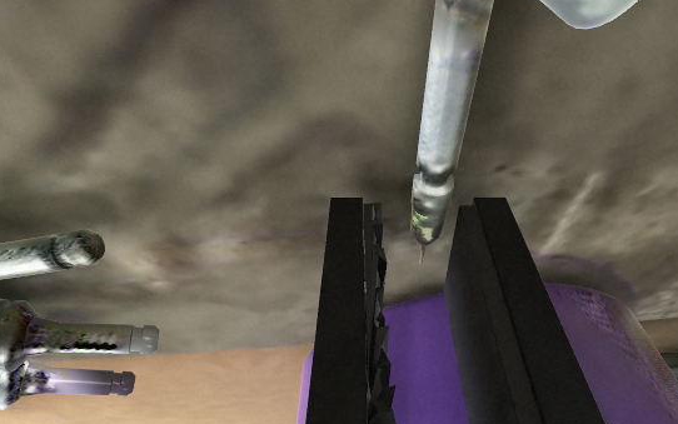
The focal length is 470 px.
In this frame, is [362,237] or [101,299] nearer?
[362,237]

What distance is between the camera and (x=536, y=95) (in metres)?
0.083

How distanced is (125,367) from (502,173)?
0.498 feet

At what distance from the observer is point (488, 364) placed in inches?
2.88

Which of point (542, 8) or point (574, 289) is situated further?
point (574, 289)

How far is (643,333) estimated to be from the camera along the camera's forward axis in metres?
0.143

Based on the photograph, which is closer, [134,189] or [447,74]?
[447,74]

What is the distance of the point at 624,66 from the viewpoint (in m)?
0.079

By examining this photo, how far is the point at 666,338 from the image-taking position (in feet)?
0.654

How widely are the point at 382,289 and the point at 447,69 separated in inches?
1.43

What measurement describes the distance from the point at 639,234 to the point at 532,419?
8.9 cm

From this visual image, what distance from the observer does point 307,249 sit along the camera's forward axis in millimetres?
119

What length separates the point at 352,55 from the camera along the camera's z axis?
7.4cm

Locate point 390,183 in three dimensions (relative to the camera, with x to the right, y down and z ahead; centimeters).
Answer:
(1.1, -0.6, 10.0)

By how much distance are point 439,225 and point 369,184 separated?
0.017m

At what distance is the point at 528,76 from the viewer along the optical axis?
0.261 feet

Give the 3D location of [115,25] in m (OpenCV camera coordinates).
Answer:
(-0.032, -0.027, 0.067)
